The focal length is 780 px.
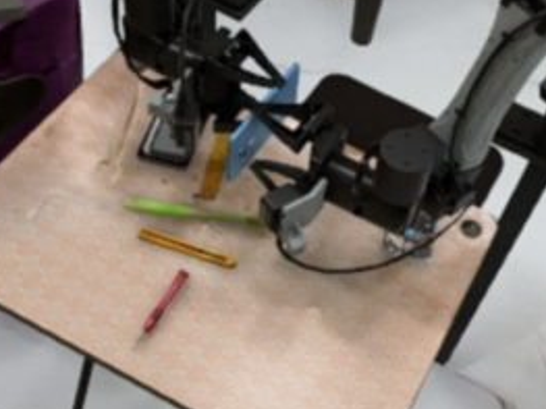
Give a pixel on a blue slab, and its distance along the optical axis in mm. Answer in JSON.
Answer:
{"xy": [241, 135], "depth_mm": 878}

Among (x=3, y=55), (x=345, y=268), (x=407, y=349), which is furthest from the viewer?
(x=3, y=55)

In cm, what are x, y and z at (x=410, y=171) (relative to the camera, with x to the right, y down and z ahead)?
(13.8, -3.3, 78.0)

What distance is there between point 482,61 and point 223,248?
0.406 meters

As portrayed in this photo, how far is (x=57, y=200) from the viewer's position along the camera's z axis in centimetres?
104.8

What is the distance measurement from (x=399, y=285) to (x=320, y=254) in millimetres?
111

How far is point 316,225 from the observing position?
1.048m

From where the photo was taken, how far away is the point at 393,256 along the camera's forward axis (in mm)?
1023

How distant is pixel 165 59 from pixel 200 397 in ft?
1.318

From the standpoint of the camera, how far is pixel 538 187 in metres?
1.181

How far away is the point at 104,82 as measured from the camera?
117.7 cm

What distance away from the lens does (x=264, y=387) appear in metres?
0.905

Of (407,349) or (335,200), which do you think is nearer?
(335,200)

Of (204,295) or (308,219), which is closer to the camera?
(308,219)

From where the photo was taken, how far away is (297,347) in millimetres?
937

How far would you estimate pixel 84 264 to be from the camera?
992mm

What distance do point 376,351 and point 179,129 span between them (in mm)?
353

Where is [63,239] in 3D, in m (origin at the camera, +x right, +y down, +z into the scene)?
(-0.264, 0.046, 1.012)
